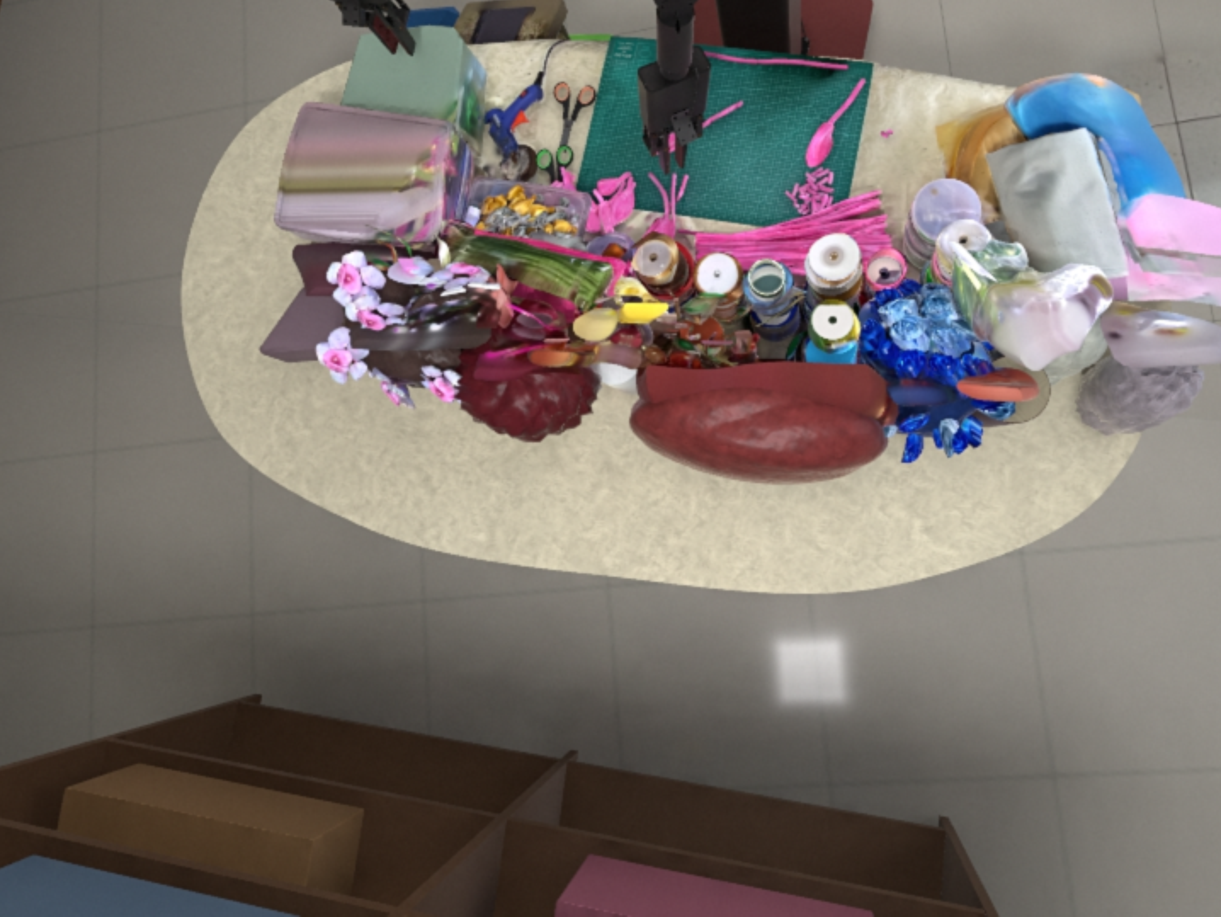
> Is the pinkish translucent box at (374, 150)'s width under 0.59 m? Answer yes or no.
yes
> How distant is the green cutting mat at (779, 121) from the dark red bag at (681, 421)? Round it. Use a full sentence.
distance from the dark red bag at (681, 421) to the green cutting mat at (779, 121) is roughly 0.6 m
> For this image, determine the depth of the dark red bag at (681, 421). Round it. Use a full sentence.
The camera sees the dark red bag at (681, 421) at a depth of 1.1 m.
